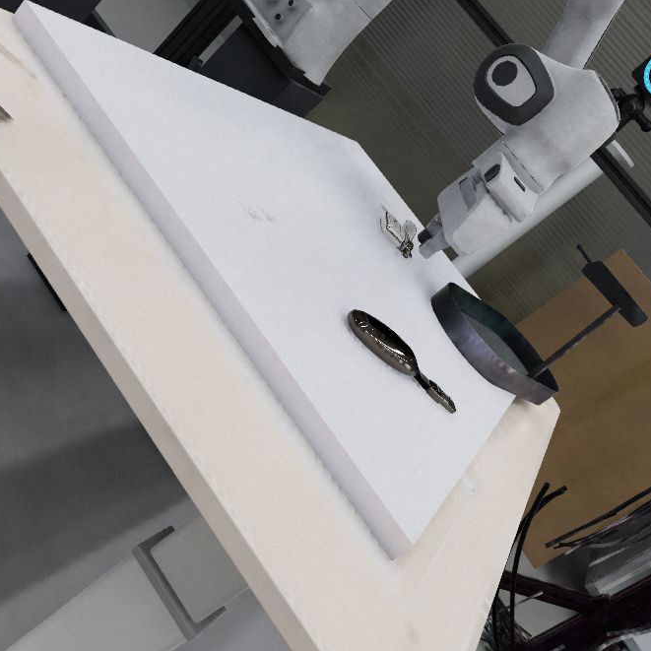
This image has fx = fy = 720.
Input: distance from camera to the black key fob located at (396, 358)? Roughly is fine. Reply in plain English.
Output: It's 66cm away.
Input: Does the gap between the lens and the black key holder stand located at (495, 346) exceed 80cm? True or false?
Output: true
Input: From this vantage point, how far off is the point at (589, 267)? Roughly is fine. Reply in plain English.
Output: 85cm or so.
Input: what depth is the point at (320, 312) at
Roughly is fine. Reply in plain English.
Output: Maybe 62cm.
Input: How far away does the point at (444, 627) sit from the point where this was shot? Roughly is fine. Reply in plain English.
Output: Depth: 49cm.
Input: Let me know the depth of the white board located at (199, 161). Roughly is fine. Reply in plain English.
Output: It's roughly 63cm from the lens.
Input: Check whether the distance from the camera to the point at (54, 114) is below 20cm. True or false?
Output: false
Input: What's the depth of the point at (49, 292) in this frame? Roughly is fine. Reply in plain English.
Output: Estimated at 141cm.
